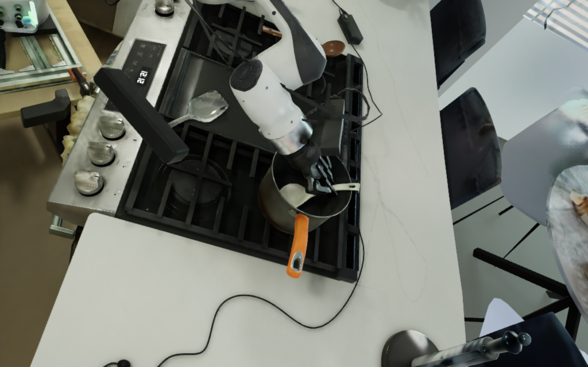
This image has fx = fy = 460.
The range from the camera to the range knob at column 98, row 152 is 96 cm.
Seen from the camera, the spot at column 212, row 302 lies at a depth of 93 cm.
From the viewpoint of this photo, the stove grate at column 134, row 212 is 94 cm away.
